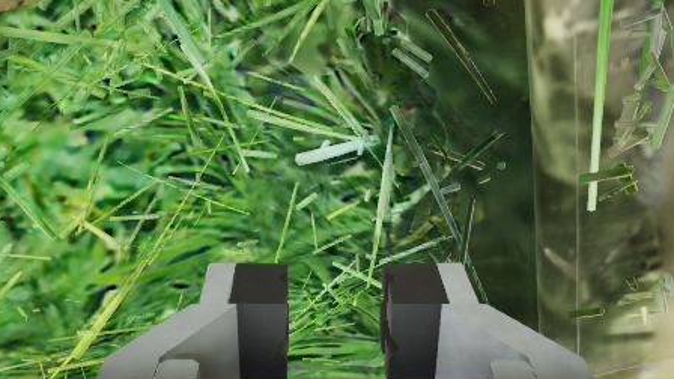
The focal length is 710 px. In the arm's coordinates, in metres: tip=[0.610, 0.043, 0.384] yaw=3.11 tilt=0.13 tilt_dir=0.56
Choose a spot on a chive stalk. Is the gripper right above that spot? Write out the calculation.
Chive stalk: pixel (605, 12)
Going straight down, the gripper lands: above the picture
Gap right in the picture ~ 0.120 m
Gap up in the picture ~ -0.005 m
Picture right, in the arm's axes = (cos(yaw), sin(yaw)) = (cos(3.11), sin(3.11)) = (-1.000, 0.032)
Picture up, in the arm's axes = (-sin(yaw), cos(yaw)) = (-0.032, -1.000)
Move = gap right * picture right + gap up * picture up = 0.120 * (-1.000, 0.032) + (-0.005) * (-0.032, -1.000) = (-0.120, 0.009) m
New position = tip + move = (0.610, 0.043) + (-0.120, 0.009) = (0.490, 0.052) m
Length of the move = sqrt((-0.120)**2 + 0.009**2) = 0.120 m
Lined up (within 0.02 m)? 0.120 >= 0.02, so no
